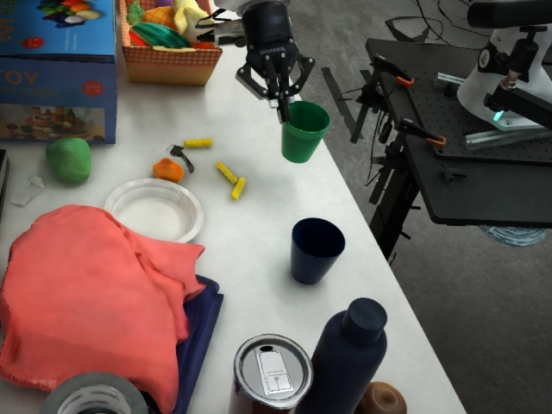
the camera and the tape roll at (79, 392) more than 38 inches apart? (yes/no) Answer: No
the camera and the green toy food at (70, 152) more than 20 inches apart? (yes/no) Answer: Yes
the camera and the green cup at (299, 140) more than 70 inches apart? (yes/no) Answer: No
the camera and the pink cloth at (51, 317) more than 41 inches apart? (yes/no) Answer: No
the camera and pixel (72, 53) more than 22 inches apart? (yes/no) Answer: Yes
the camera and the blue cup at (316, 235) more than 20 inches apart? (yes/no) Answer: Yes
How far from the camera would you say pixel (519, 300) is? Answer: ~88.7 inches
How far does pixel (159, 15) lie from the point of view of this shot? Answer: ~50.0 inches
